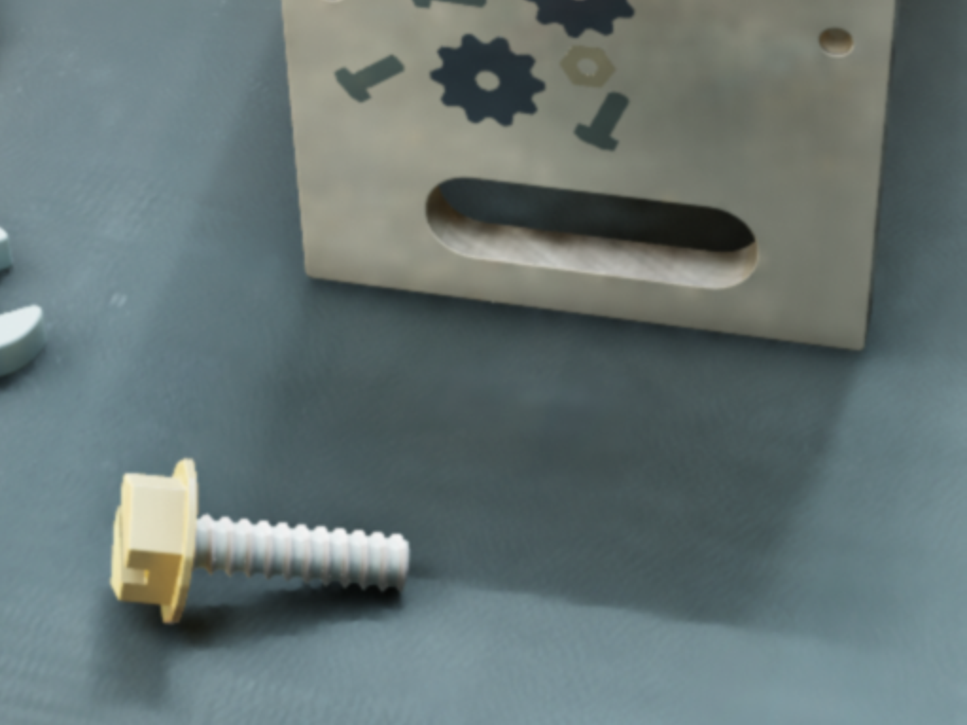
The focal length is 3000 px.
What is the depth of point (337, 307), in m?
0.684
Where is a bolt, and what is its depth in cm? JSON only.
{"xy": [148, 512], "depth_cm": 60.1}
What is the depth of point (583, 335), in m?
0.671
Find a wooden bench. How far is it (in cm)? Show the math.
Position in the image: (458, 2)
Endpoints: (291, 118), (889, 118)
Size in pixels = 889 - 291 = 598 px
True size ≈ 12.9 cm
Distance = focal length · true size / size in pixels = 3000 · 12.9 / 598 = 64.7 cm
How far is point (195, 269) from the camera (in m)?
0.696
